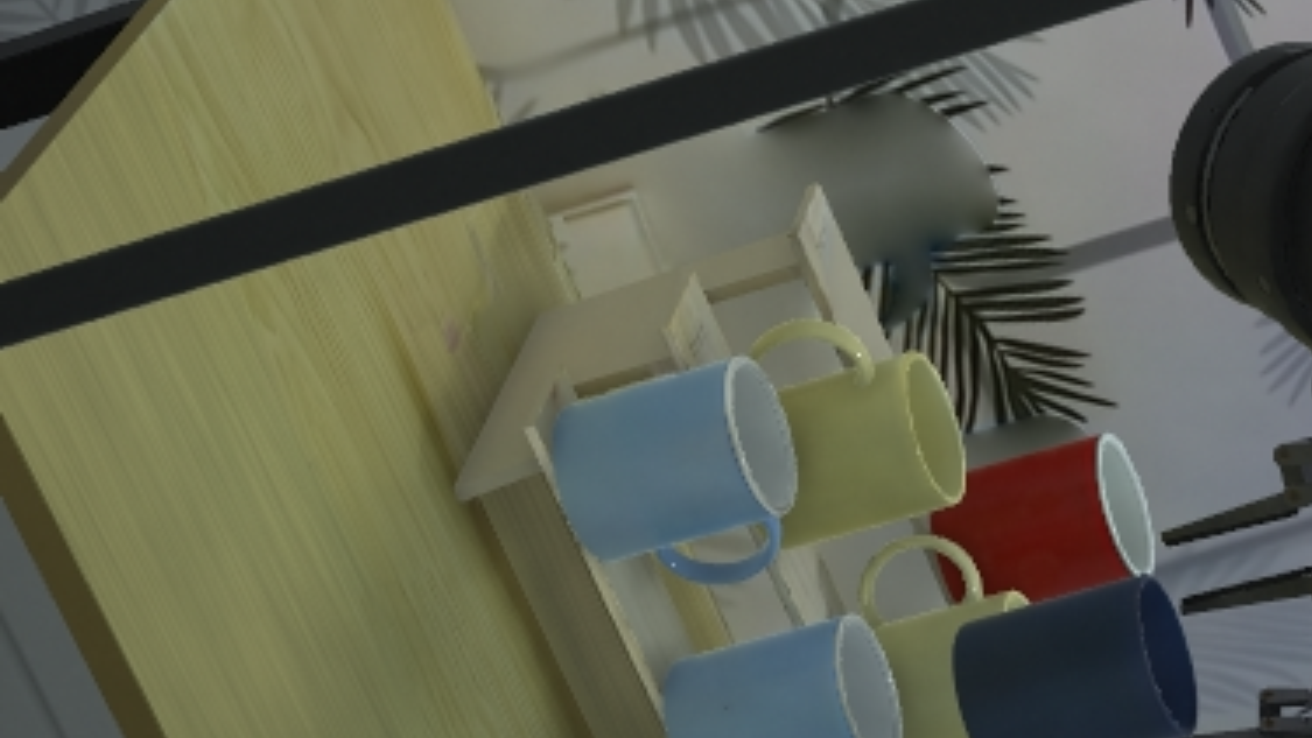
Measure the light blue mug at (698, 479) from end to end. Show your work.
Real size ≈ 12.0 cm
Edge pixels: (567, 517), (793, 453)
Apparent size = √((793 − 567)² + (517 − 453)²) = 235 px
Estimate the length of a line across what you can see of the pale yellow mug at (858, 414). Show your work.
Real size ≈ 10.3 cm
Edge pixels: (844, 329), (877, 527)
Apparent size = √((877 − 844)² + (527 − 329)²) = 201 px
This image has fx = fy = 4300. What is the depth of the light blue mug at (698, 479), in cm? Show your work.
Distance = focal length × real size ÷ apparent size = 4300 × 12.0 ÷ 235 = 219.6 cm
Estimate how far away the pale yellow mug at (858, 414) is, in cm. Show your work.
Distance = focal length × real size ÷ apparent size = 4300 × 10.3 ÷ 201 = 220.3 cm
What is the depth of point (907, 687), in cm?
217.1
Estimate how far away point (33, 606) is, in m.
3.17
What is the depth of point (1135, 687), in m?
2.01
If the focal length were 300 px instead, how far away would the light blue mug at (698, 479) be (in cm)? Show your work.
Distance = focal length × real size ÷ apparent size = 300 × 12.0 ÷ 235 = 15.3 cm
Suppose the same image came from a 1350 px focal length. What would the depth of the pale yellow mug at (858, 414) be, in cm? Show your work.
Distance = focal length × real size ÷ apparent size = 1350 × 10.3 ÷ 201 = 69.2 cm
